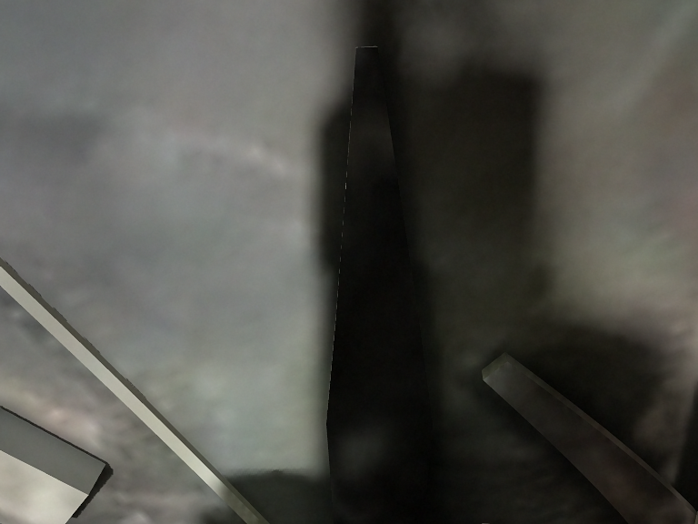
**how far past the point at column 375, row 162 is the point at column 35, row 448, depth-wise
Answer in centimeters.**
2.3

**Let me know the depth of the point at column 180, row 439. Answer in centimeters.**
10.5

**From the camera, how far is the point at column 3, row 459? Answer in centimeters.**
9.8

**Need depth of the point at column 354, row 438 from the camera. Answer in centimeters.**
9.8

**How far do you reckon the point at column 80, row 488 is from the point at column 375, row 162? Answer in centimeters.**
8.6

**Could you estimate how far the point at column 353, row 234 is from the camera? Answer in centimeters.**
8.3

